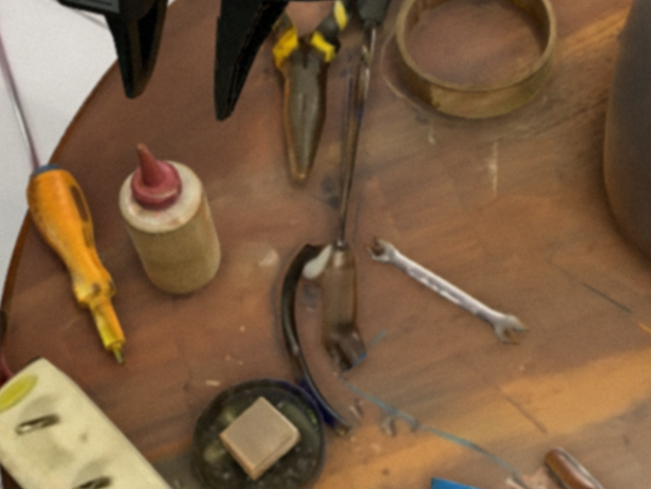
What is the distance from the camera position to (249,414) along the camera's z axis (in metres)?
0.756

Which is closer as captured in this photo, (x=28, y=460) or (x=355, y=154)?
(x=28, y=460)

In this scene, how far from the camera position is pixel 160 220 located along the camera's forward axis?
75.1 centimetres

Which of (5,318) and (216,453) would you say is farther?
(5,318)

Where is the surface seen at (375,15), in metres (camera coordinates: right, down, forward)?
(0.028, -0.130, 0.863)

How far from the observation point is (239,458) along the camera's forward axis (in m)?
0.748

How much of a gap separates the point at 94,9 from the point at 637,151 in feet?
0.891

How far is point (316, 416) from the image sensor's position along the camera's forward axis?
2.533 ft

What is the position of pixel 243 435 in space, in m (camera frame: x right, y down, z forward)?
(-0.040, 0.094, 0.752)

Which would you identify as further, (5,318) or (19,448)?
(5,318)

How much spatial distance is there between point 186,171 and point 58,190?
0.319ft

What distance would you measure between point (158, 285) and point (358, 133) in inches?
5.40

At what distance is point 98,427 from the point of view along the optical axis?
2.475ft

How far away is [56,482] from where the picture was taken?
2.447ft

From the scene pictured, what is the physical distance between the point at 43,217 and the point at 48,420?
12.1 cm

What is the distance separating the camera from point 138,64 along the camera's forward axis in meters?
0.741

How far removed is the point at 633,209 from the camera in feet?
2.546
